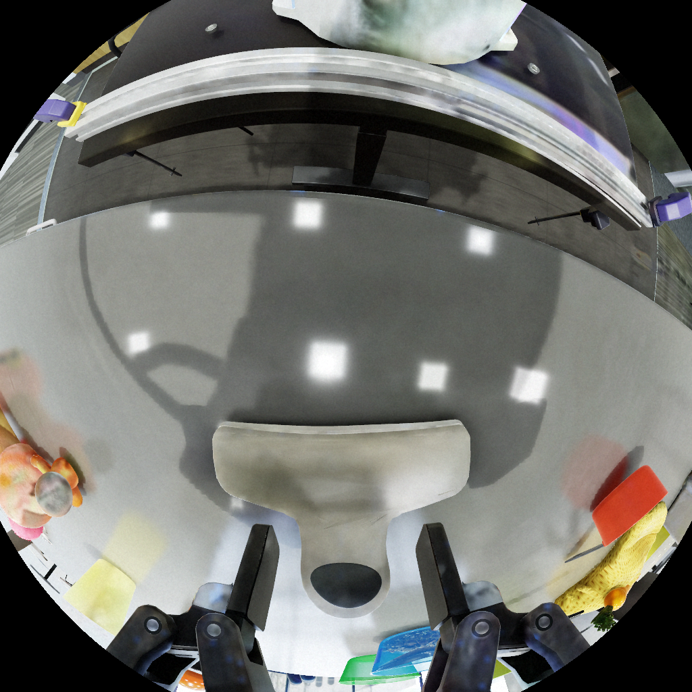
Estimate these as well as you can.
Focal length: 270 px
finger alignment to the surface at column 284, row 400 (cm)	2.1 left, then 4.9 up
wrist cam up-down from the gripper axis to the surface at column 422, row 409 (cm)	4.5 up
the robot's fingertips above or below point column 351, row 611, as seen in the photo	above
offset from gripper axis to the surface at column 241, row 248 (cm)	3.3 left, then 9.9 up
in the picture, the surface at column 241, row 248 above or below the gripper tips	above
